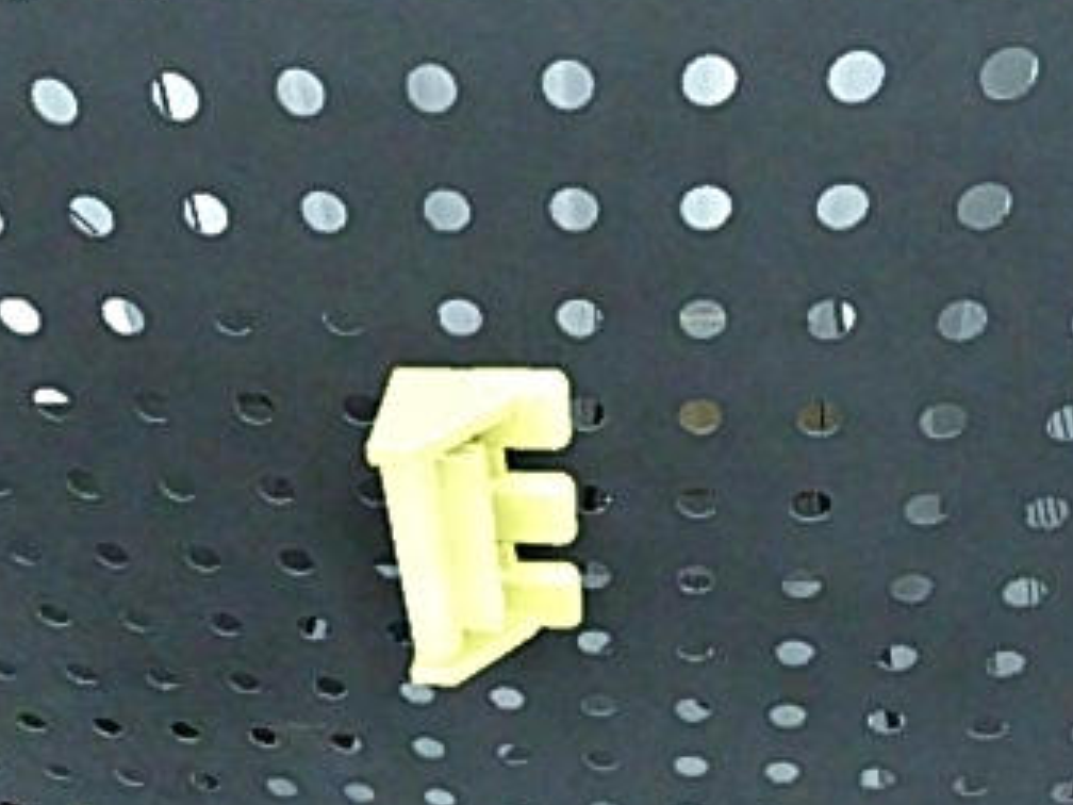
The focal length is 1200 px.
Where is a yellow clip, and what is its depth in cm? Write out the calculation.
Position in the image: (455, 563)
Edge pixels: (399, 561), (494, 543)
Size in pixels = √((494 - 399)² + (561 - 543)²) = 97 px
Actual size ≈ 1.4 cm
Depth = focal length · actual size / size in pixels = 1200 · 1.4 / 97 = 17.3 cm
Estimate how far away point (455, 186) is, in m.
0.147
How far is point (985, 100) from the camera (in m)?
0.132
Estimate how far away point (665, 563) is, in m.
0.184
